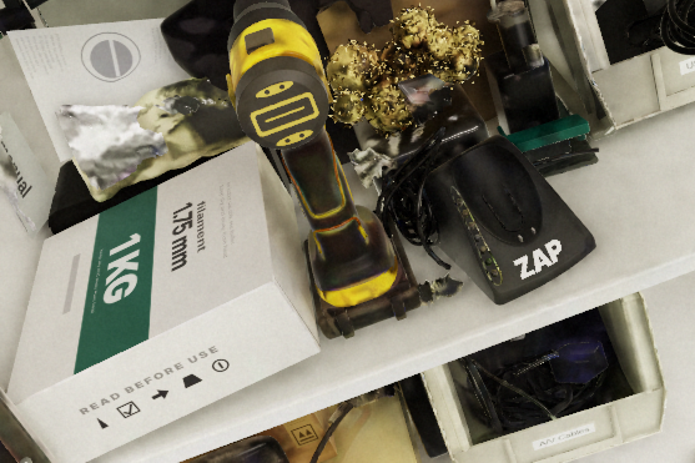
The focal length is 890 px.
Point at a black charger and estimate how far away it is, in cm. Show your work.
Position in the image: (533, 243)
Opposite edges: (448, 161), (550, 281)
Apparent span = √((550 − 448)² + (281 − 161)²) = 157 px
Real span ≈ 11.2 cm
Depth = focal length × real span / apparent span = 890 × 11.2 / 157 = 63.5 cm
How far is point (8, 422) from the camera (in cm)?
50.0
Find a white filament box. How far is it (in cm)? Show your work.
Position in the image: (159, 276)
Opposite edges: (11, 376), (300, 239)
Apparent span = √((300 − 11)² + (376 − 239)²) = 320 px
Real span ≈ 21.8 cm
Depth = focal length × real span / apparent span = 890 × 21.8 / 320 = 60.6 cm
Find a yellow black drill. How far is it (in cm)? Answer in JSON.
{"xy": [285, 99], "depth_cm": 51.2}
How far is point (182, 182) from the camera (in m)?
0.72
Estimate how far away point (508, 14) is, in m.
0.68
